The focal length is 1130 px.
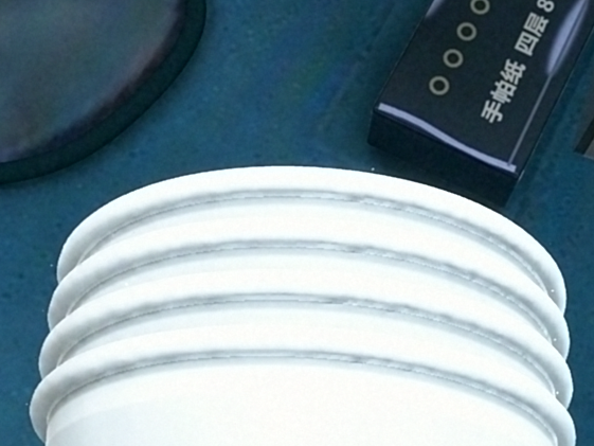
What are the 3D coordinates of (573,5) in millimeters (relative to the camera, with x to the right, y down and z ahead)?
(91, -71, 373)

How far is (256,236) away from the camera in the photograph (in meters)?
0.13

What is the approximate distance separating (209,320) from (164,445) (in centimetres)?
1.4

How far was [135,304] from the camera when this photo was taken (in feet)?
0.42

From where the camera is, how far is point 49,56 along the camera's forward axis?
1.252 feet

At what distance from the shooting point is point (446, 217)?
0.439ft

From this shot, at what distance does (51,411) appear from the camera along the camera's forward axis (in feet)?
0.46

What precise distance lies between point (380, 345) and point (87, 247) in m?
0.05

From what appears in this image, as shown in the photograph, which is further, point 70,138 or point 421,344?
point 70,138

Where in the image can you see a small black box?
(462, 116)

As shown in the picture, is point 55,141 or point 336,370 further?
point 55,141

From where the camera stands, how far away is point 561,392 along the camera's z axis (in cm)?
14.4

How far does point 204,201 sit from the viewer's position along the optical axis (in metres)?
0.13

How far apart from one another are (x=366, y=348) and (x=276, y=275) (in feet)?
0.04

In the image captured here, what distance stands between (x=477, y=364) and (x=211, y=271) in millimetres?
31

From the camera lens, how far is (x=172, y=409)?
0.12 metres

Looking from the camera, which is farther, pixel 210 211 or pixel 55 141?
pixel 55 141

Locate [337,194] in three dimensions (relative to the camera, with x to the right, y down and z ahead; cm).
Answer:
(0.5, -0.3, 13.1)
